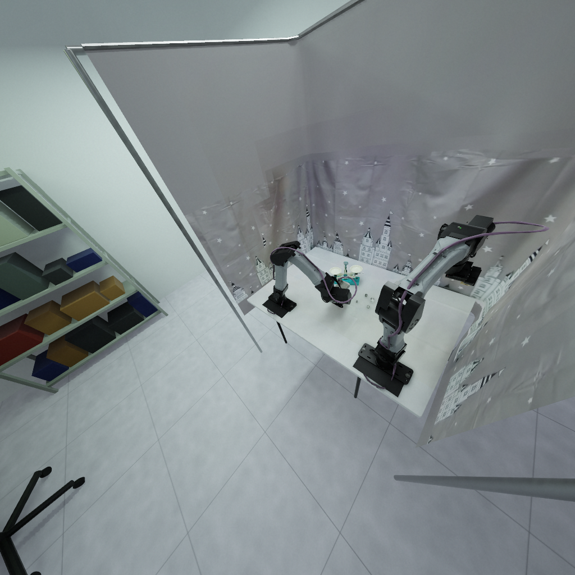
Prompt: How far from the camera would you say the spot at <390, 374> is?
Response: Close to 27.7 inches.

Prompt: From the camera, how far is the spot at <446, 342>?
Response: 29.7 inches.

Prompt: From where this photo was taken, how far away is the spot at <328, 297>?
Response: 33.1 inches, roughly.

